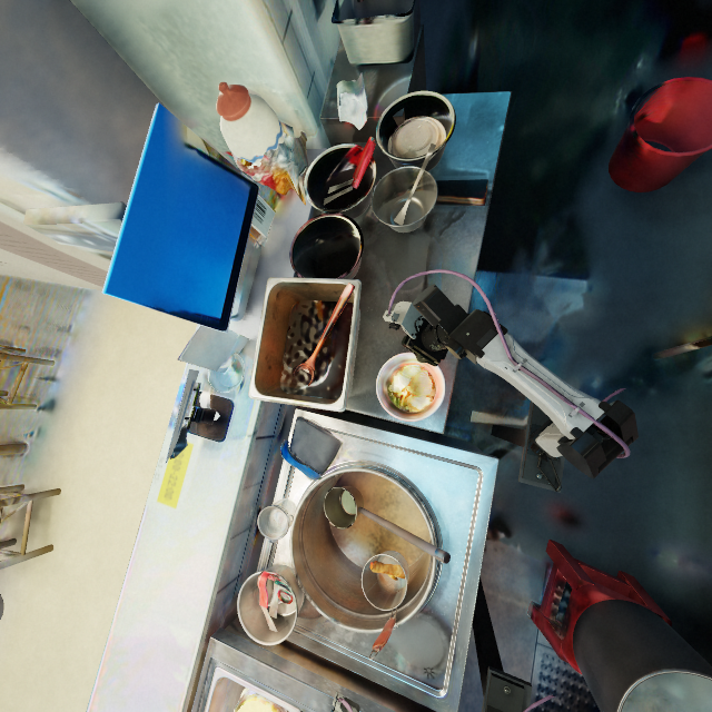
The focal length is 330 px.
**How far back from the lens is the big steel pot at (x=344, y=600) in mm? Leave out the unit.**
979

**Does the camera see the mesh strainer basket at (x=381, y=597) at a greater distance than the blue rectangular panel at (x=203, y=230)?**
yes

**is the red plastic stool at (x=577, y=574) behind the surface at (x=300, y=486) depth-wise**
yes

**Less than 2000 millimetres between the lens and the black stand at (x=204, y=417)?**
yes

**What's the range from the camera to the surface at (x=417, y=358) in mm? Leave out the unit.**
799

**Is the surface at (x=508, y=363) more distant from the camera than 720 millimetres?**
no

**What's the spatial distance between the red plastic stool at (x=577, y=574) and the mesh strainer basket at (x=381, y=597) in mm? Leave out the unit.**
802

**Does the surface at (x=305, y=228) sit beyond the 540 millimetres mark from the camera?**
yes

